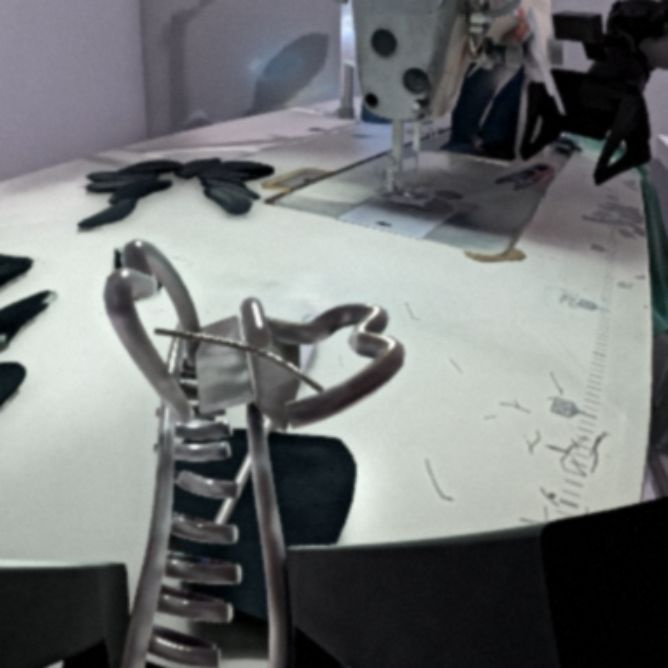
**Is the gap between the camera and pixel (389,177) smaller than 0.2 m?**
No

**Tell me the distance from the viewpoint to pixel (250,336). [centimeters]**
About 7.8 cm.

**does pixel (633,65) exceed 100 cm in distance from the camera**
No

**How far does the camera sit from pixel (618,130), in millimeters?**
Roughly 419 mm.

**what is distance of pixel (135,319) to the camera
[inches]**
It's roughly 2.5 in from the lens.

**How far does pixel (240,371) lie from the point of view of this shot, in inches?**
Approximately 3.2 in.

